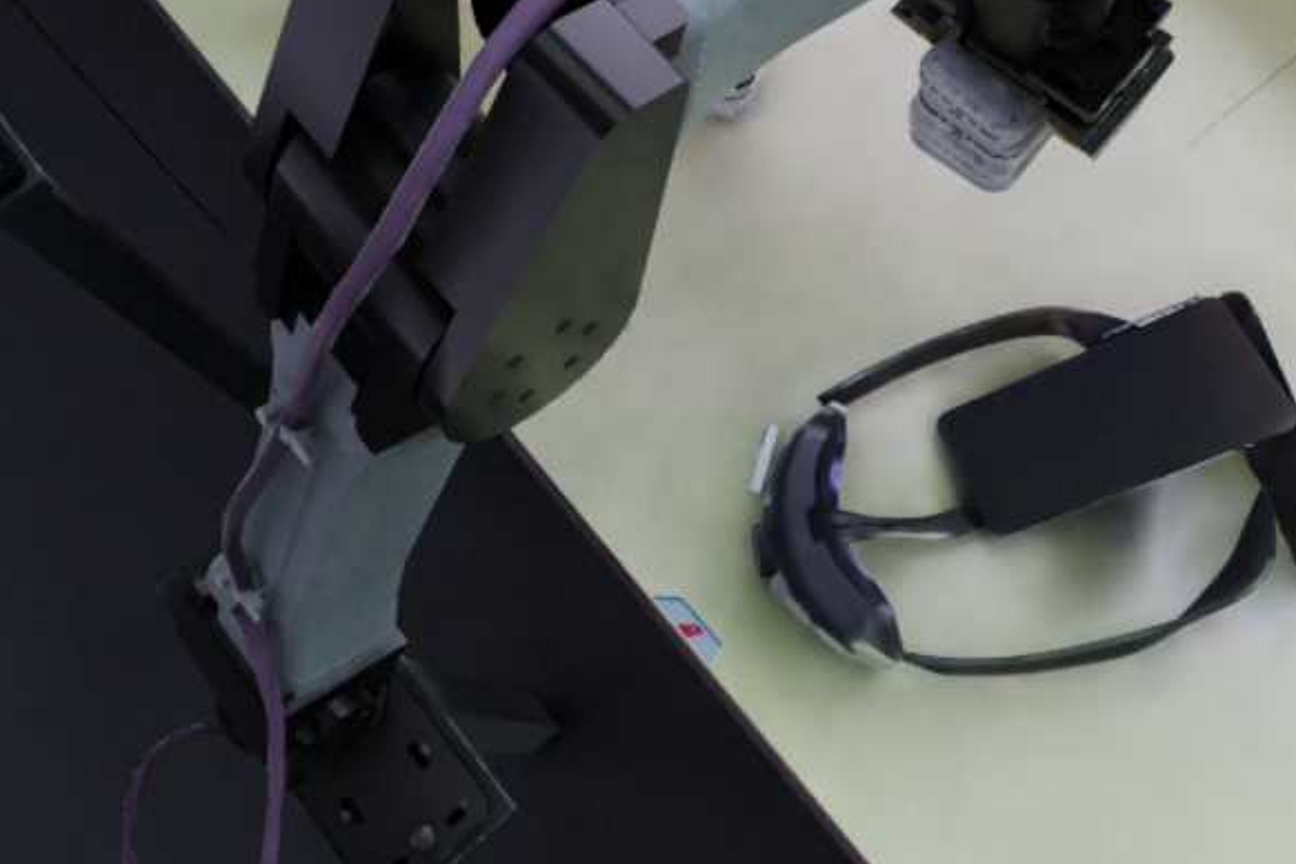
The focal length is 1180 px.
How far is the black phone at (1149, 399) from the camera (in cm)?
58.5
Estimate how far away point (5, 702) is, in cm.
136.3
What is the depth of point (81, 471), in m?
1.446
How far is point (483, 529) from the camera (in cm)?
140.9
